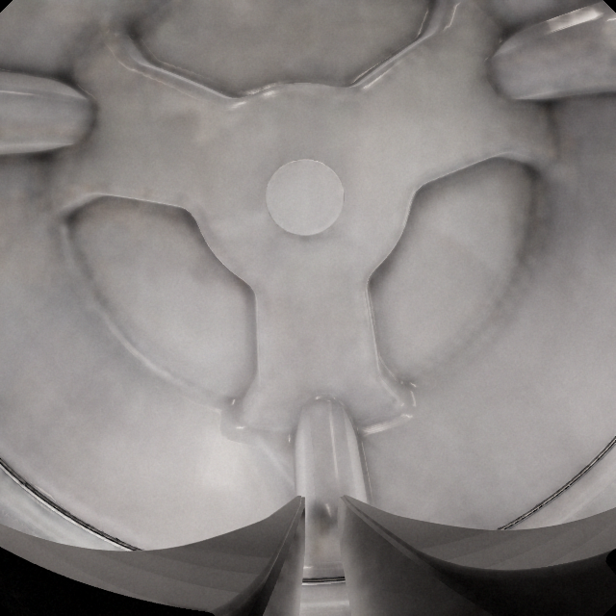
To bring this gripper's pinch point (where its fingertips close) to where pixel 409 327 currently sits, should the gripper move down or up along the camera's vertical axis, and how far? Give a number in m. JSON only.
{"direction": "up", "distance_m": 0.053}

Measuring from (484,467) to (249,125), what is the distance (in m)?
0.148

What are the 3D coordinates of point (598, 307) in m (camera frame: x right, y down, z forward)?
(0.108, 0.000, 0.072)

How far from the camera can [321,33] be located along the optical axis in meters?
0.076

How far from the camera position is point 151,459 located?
0.097 m

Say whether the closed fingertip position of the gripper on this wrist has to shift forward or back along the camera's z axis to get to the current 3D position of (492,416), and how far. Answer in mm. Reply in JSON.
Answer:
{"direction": "forward", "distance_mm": 23}

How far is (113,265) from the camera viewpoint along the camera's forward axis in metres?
0.112

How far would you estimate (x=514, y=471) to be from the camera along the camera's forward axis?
7.8 cm

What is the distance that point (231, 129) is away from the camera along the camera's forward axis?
0.259 feet

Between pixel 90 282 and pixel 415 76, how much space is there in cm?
15.8

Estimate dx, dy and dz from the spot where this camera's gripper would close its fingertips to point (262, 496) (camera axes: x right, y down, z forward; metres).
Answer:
(-0.023, 0.016, 0.026)

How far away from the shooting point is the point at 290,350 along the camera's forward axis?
0.114 metres

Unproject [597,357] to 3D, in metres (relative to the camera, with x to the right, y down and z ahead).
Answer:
(0.105, 0.018, 0.068)

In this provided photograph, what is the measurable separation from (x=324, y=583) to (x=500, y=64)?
0.190 metres

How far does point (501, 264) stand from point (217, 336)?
138mm

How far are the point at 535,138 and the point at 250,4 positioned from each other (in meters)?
0.123

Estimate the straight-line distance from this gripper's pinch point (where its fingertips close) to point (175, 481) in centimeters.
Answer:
6.0

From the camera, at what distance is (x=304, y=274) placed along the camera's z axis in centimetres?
10.1

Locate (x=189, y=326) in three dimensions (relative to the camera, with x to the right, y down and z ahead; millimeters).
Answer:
(-54, 9, 126)

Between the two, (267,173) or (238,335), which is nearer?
(267,173)

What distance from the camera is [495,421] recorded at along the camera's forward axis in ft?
0.323

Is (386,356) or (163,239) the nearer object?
(163,239)

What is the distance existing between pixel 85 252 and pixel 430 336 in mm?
169

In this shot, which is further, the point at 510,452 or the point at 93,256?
the point at 93,256

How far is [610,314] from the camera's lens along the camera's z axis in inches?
2.58
